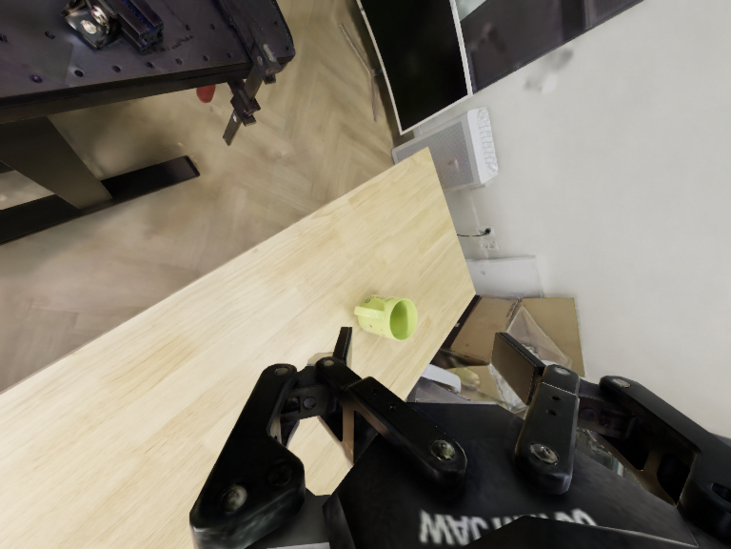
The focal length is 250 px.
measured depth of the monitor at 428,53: 117.7 centimetres
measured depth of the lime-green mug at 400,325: 54.0 centimetres
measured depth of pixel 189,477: 34.9 centimetres
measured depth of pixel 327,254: 48.8 centimetres
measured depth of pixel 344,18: 131.2 centimetres
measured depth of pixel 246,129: 101.7 centimetres
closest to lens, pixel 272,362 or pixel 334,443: pixel 272,362
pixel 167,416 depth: 33.2 centimetres
